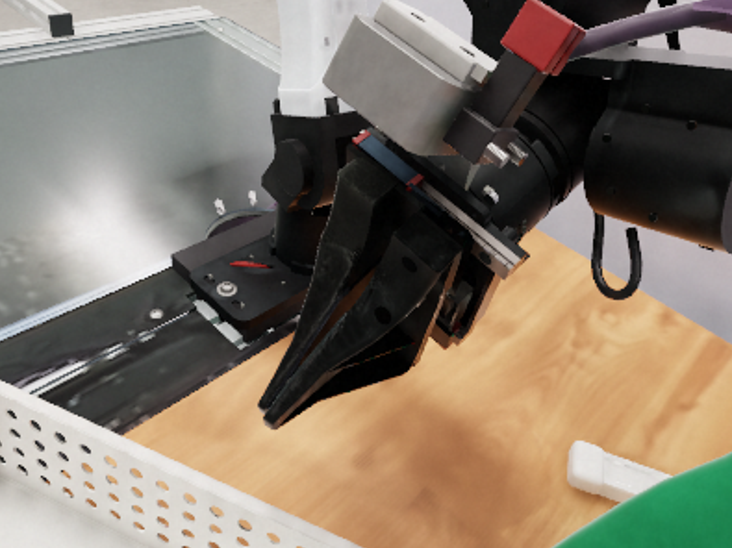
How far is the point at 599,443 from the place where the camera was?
0.453 m

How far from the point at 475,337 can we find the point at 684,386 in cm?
17.9

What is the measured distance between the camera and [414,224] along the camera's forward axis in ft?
0.710

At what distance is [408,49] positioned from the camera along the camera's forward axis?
17.2 centimetres

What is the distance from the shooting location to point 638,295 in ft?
1.953

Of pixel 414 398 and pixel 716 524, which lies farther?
pixel 414 398

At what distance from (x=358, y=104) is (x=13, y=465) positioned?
303 millimetres

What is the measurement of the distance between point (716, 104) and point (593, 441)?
0.993 feet

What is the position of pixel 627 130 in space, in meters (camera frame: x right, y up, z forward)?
(0.104, 0.057, 0.241)

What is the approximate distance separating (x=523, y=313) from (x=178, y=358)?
0.293 m

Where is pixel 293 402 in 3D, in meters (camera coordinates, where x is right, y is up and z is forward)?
(-0.030, -0.054, 0.263)

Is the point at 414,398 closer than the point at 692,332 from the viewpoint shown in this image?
Yes

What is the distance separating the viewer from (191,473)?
30.0 cm

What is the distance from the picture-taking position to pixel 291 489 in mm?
390

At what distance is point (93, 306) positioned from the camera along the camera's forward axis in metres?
0.471

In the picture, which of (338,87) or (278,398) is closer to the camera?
(338,87)

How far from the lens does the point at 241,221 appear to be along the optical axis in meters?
0.608

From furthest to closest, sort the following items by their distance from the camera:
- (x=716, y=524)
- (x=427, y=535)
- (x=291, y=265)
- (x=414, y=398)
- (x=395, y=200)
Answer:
(x=291, y=265)
(x=414, y=398)
(x=427, y=535)
(x=395, y=200)
(x=716, y=524)

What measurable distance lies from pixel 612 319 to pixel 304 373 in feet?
1.292

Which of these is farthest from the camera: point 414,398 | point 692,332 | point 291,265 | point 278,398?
point 692,332

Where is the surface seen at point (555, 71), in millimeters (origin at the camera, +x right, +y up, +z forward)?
(53, 57, 168)

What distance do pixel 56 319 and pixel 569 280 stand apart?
44.8cm

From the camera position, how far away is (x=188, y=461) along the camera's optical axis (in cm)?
39.3
